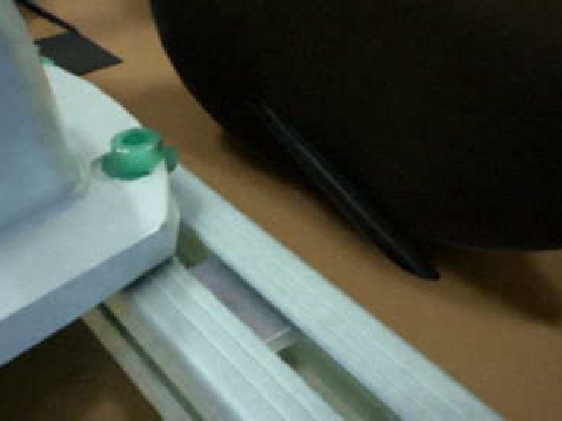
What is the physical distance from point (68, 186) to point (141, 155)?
2.0 cm

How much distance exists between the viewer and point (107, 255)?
0.510 ft

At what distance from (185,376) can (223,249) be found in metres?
0.034

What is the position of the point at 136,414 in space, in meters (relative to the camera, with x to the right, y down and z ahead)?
(-0.034, 0.049, 0.184)

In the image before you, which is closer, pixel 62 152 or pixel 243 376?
pixel 243 376

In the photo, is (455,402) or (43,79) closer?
(455,402)

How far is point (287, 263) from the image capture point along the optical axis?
0.170 meters

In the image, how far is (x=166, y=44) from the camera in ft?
0.912

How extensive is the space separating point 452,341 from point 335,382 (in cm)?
5.6

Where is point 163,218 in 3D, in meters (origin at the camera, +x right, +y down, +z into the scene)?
(-0.025, 0.002, 0.165)

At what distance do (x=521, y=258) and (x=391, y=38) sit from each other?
7.8 cm

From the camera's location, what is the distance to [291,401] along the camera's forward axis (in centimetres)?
13.8

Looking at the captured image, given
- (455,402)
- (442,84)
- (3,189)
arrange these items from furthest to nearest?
(442,84), (3,189), (455,402)

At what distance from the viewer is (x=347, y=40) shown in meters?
0.211

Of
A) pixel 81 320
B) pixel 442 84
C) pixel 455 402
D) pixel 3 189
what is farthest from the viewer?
pixel 81 320

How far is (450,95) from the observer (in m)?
0.185

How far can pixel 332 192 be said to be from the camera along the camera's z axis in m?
0.237

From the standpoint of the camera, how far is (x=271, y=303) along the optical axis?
0.161 m

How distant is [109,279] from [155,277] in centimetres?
1.5

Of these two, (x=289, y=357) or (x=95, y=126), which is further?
(x=95, y=126)

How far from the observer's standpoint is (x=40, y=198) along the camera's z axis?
163 millimetres

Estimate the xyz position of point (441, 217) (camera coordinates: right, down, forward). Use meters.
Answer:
(0.043, 0.002, 0.208)
